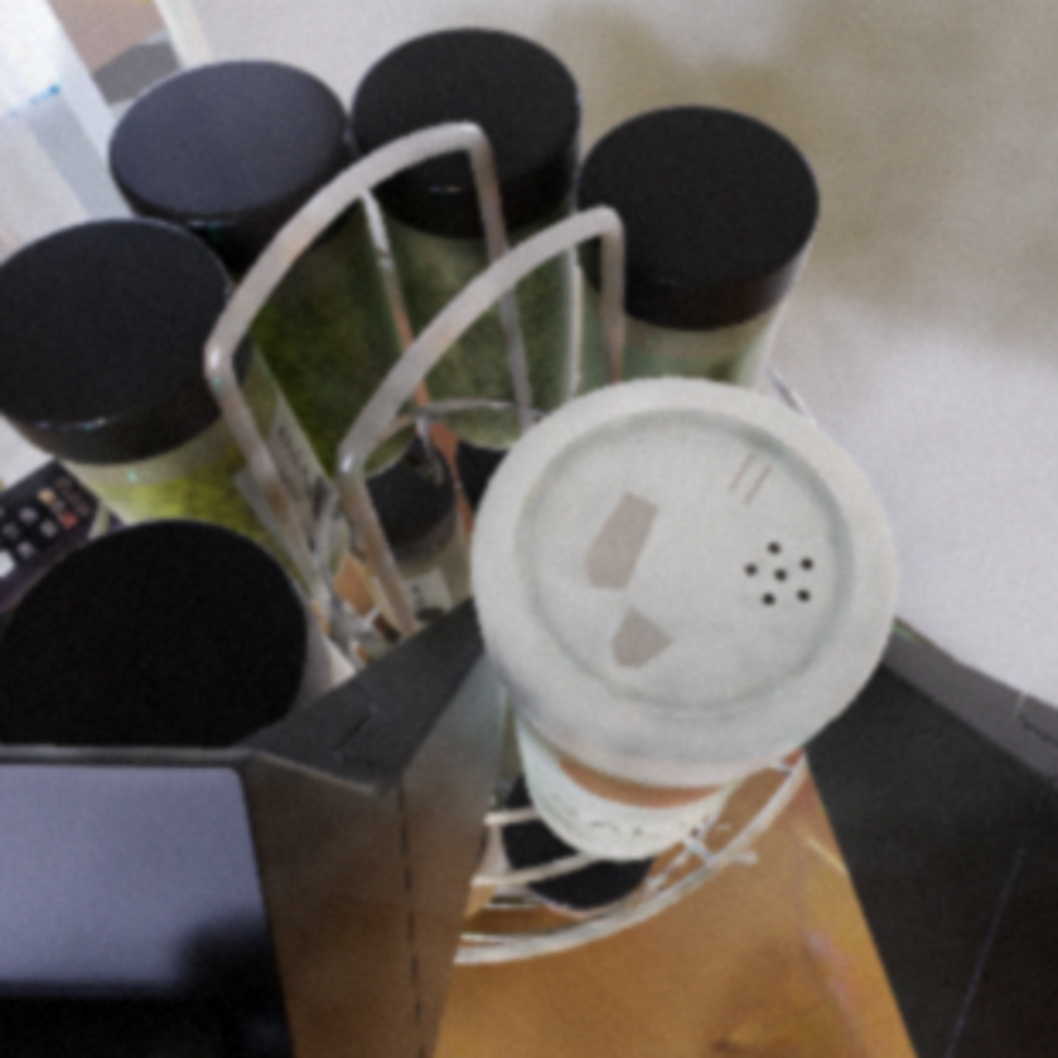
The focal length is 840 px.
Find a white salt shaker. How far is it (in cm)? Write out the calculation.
Location: (674, 653)
Edge pixels: (512, 708), (842, 448)
Span in the image = sqrt((842 - 512)^2 + (708 - 448)^2) = 420 px
True span ≈ 4.2 cm
Distance from the camera = focal length * true span / span in the image = 840 * 4.2 / 420 = 8.4 cm
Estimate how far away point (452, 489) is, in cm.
27.3
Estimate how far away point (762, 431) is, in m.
0.086
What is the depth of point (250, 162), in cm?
15.3
